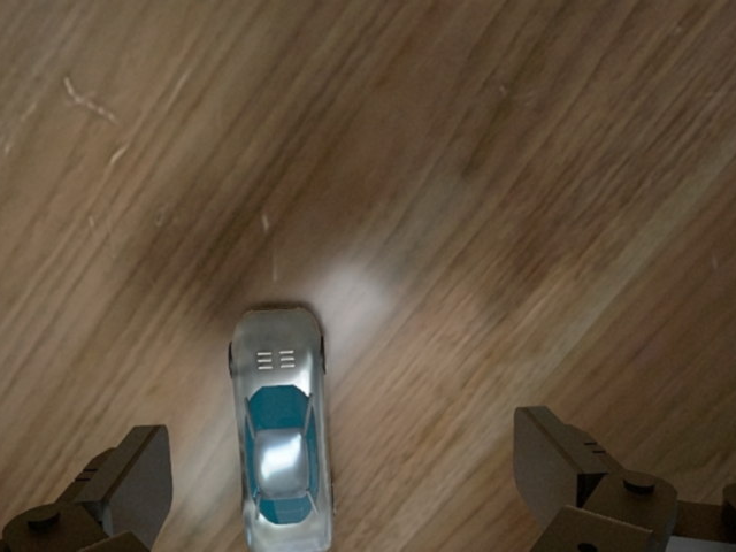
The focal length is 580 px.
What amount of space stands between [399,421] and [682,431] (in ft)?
0.357

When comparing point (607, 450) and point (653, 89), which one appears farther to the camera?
point (607, 450)

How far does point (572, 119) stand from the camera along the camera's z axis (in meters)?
0.202

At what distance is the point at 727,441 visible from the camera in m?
0.225

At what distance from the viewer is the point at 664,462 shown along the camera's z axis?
0.225 meters

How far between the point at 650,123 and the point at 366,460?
0.158 metres

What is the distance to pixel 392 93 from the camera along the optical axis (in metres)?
0.196

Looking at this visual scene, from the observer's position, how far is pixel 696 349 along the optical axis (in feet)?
0.716

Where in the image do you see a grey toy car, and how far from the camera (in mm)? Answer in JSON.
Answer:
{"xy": [267, 347], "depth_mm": 195}

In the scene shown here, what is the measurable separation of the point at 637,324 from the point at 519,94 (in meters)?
0.095

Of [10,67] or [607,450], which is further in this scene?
[607,450]

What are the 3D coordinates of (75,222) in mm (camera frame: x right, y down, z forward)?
(-100, -18, 196)

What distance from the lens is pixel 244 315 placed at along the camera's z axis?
19.8cm

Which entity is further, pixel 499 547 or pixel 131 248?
pixel 499 547

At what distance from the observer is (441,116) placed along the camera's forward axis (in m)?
0.199

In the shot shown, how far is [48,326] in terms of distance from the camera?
0.660ft

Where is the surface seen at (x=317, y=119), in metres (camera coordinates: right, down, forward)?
(-0.017, -0.053, 0.196)

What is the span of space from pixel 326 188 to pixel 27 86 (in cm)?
10.3
